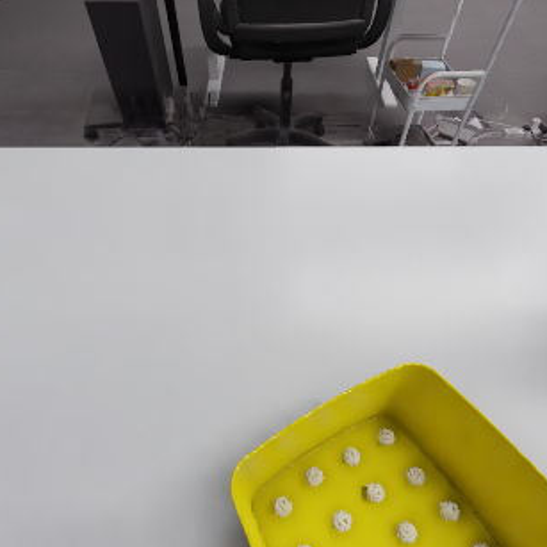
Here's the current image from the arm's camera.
- measured depth of pixel (439,439): 16.1 cm
- pixel (546,408) to pixel (414,348) straight line: 8.0 cm
- pixel (161,382)–pixel (439,439) distance: 15.9 cm
- depth to pixel (161,382): 20.1 cm
- camera range to pixel (546,408): 19.5 cm
- sensor-to-pixel (332,348) distance: 22.1 cm
